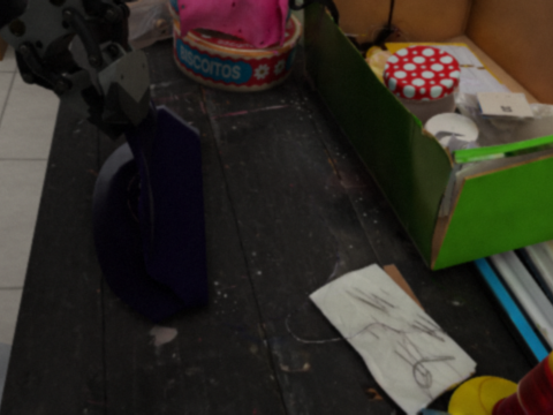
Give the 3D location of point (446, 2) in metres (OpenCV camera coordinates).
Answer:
(0.187, -0.225, 0.631)

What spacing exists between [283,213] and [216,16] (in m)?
0.22

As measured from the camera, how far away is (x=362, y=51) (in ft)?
2.07

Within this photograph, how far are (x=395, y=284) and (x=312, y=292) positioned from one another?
0.06 metres

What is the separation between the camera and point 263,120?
566mm

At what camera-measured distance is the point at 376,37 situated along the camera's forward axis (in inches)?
24.94

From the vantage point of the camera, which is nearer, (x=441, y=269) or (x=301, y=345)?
(x=301, y=345)

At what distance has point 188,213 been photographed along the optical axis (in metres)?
0.44

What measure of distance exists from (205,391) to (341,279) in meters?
0.13

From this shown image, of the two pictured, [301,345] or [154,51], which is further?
[154,51]

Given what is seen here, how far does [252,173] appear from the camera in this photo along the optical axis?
505 millimetres

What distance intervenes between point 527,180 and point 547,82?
213 millimetres

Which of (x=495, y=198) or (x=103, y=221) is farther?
(x=103, y=221)

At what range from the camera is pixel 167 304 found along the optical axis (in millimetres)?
384

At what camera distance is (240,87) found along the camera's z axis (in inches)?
23.28

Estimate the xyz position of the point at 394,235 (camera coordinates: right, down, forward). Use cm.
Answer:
(9.8, 2.3, 47.4)

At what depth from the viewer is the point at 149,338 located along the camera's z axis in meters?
0.37
